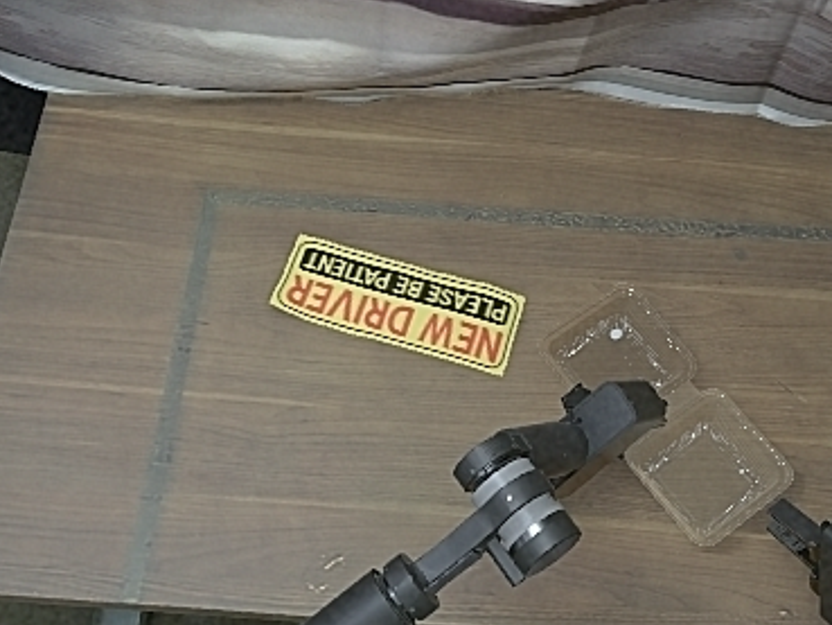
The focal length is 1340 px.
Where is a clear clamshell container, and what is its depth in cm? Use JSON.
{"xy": [711, 479], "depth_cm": 139.8}
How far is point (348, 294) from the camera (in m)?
1.49
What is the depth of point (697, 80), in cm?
161.8
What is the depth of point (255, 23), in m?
1.47
